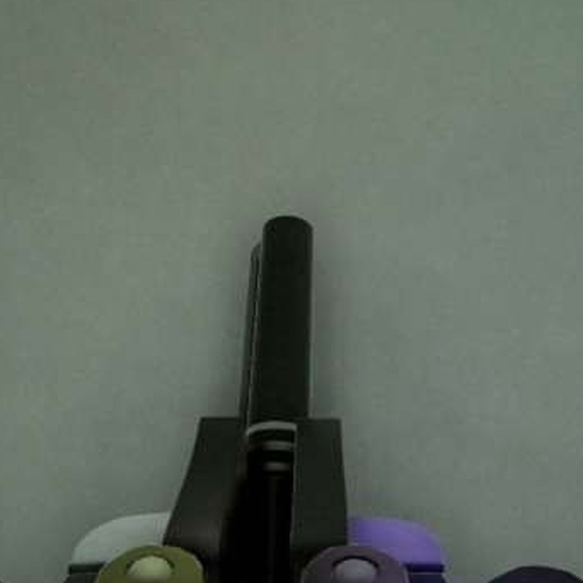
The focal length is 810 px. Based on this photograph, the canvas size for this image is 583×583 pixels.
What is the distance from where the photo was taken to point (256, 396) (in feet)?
0.446

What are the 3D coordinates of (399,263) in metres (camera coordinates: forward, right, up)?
(0.182, 0.024, 0.006)

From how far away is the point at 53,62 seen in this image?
217 mm

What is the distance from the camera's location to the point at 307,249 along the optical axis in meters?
0.152

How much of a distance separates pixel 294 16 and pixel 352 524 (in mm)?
160

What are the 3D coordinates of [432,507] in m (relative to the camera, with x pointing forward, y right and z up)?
(0.151, 0.027, -0.041)

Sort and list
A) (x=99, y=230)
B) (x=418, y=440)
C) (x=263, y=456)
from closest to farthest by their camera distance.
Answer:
(x=263, y=456) → (x=418, y=440) → (x=99, y=230)

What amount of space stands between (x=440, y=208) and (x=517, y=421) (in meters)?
0.055

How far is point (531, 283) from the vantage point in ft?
0.584

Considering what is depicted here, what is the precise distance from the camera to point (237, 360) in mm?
169

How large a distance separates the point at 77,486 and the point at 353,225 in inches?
3.27

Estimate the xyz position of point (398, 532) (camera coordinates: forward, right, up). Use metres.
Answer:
(0.100, 0.014, -0.031)

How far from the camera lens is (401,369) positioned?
0.167 meters

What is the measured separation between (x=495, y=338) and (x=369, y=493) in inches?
1.75

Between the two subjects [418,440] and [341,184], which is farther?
[341,184]

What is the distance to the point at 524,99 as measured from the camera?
0.681ft

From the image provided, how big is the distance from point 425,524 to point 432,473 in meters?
0.010

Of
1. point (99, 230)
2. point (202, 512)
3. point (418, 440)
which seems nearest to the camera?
point (202, 512)

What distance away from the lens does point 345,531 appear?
97mm

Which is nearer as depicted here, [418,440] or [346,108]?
[418,440]

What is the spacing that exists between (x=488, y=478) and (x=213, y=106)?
114 millimetres

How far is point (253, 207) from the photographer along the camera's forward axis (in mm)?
191

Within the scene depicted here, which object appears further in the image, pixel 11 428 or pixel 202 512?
pixel 11 428
